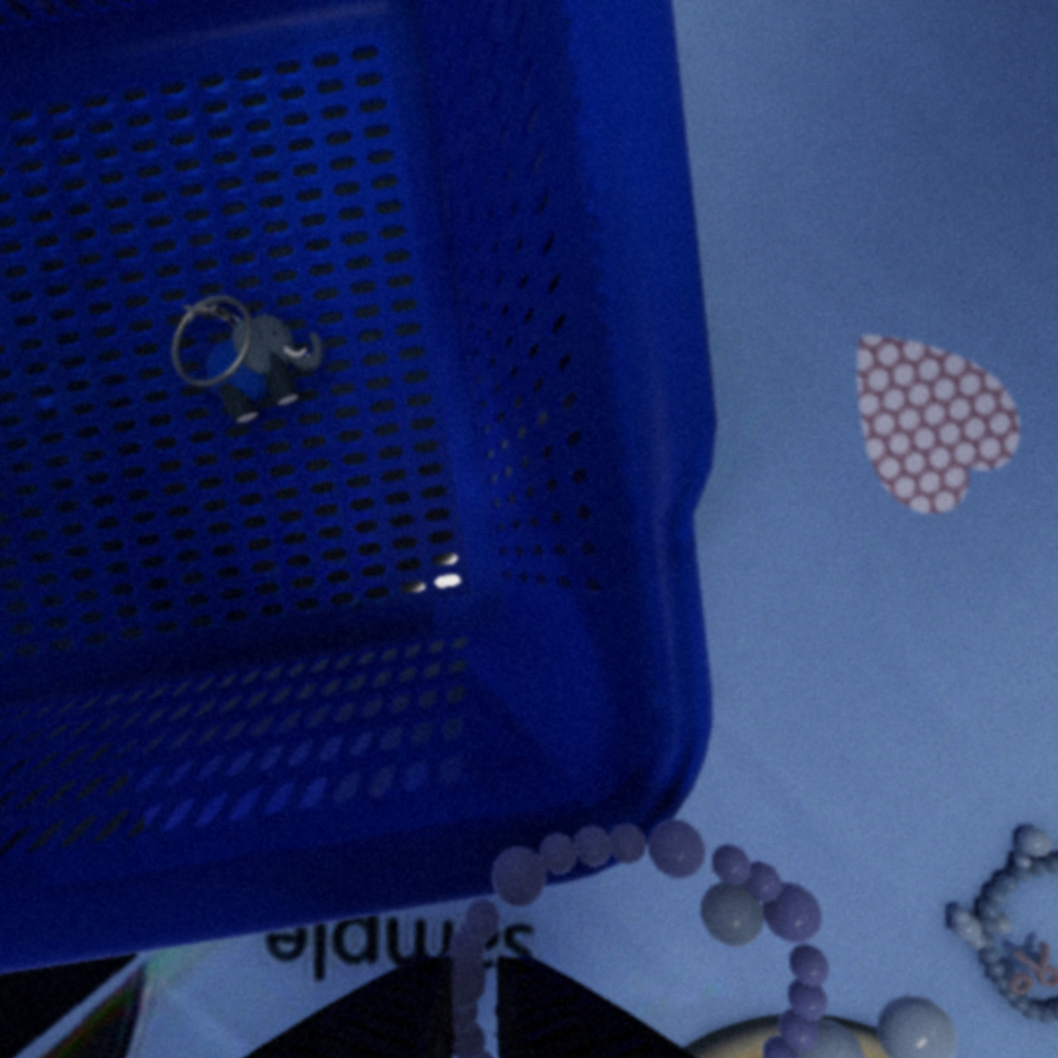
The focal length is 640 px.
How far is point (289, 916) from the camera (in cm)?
11.6
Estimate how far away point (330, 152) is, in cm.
19.9
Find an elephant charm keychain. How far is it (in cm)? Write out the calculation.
Position in the image: (233, 372)
Edges: (174, 333), (295, 386)
Apparent span = √((295 - 174)² + (386 - 333)²) = 132 px
Physical span ≈ 4.3 cm
Depth = focal length × physical span / apparent span = 640 × 4.3 / 132 = 20.8 cm
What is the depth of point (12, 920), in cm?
11.7
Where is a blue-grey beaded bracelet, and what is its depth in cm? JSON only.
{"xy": [976, 938], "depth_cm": 22.5}
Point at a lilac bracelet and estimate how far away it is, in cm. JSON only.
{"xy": [814, 1043], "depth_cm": 9.1}
